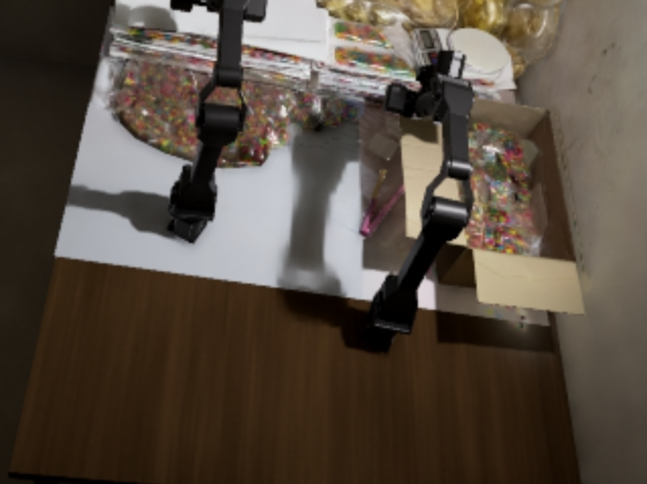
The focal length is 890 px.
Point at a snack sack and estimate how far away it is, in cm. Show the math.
Position in the image: (345, 5)
Edge pixels: (316, 0), (415, 24)
Size in pixels = sqrt((415 - 316)^2 + (24 - 0)^2) = 102 px
Physical size: about 25.5 cm
Distance = focal length * physical size / size in pixels = 890 * 25.5 / 102 = 222.5 cm
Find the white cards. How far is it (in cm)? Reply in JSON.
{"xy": [289, 45], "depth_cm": 205.1}
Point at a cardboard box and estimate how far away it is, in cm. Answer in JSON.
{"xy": [548, 272], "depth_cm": 187.9}
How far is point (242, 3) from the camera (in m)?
1.57
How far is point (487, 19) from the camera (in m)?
2.25
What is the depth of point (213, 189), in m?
1.76
